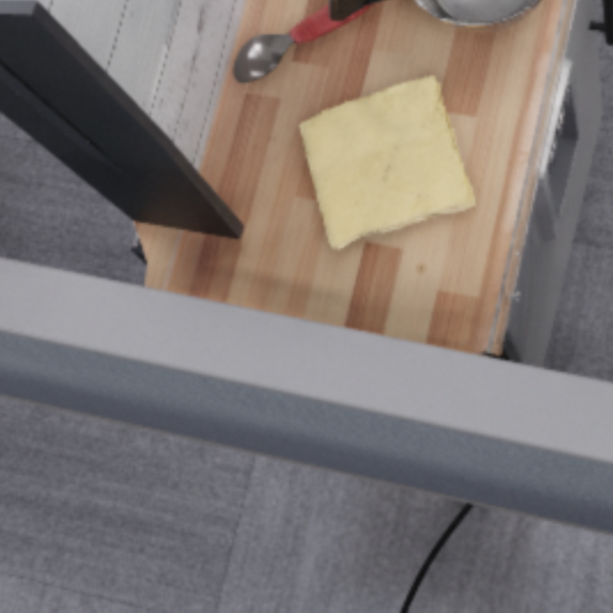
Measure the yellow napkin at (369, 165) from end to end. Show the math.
Physical span ≈ 10.9 cm
Endpoints: (314, 183), (454, 140)
Span in pixels = sqrt((454 - 314)^2 + (183 - 140)^2) = 146 px
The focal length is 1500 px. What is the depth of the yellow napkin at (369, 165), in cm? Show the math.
Depth = focal length * physical span / span in pixels = 1500 * 10.9 / 146 = 112.0 cm
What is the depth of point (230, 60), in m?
1.171
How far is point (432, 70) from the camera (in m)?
1.141
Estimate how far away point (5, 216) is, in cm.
182.5
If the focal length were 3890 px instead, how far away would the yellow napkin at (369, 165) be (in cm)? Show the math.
Depth = focal length * physical span / span in pixels = 3890 * 10.9 / 146 = 290.4 cm
